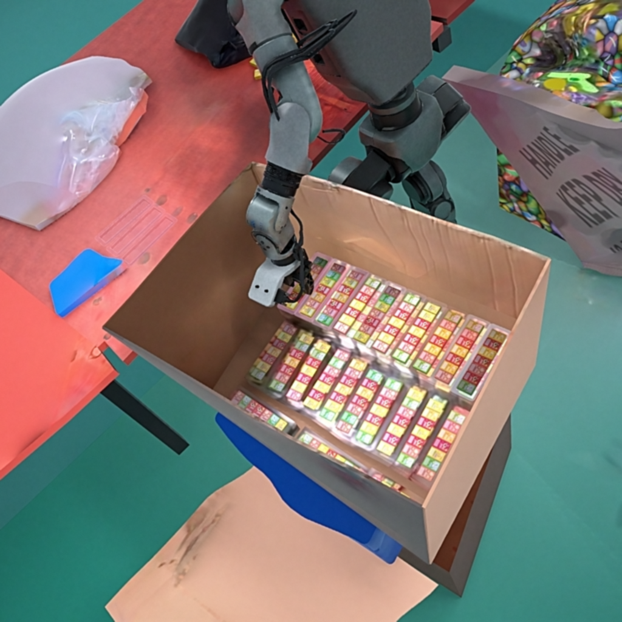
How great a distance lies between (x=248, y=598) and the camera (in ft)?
3.970

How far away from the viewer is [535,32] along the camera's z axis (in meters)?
1.514

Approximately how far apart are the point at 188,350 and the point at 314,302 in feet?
0.789

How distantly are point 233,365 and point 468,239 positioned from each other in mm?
534

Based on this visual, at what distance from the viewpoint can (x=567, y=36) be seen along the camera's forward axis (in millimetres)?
1465

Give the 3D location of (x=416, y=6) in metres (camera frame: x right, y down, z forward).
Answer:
(0.164, -0.473, 1.001)

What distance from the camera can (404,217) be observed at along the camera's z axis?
3.147 ft

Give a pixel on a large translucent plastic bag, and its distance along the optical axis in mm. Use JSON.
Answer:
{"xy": [76, 121], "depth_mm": 1398}

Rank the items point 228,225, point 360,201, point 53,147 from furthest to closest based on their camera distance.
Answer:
point 53,147 → point 228,225 → point 360,201

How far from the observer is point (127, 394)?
1.493 meters

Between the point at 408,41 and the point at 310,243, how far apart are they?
15.67 inches

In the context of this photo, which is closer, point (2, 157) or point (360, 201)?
point (360, 201)

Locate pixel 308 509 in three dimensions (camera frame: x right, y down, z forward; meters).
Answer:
(-0.004, 0.325, 1.055)

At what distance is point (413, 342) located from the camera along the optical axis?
107.1 centimetres

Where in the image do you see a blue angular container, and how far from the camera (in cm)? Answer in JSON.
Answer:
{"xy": [66, 298], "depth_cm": 123.6}

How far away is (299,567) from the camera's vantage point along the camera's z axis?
1.220 metres

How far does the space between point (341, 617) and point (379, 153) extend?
83.7 cm

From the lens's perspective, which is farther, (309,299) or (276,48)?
(309,299)

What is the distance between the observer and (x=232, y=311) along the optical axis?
120.1cm
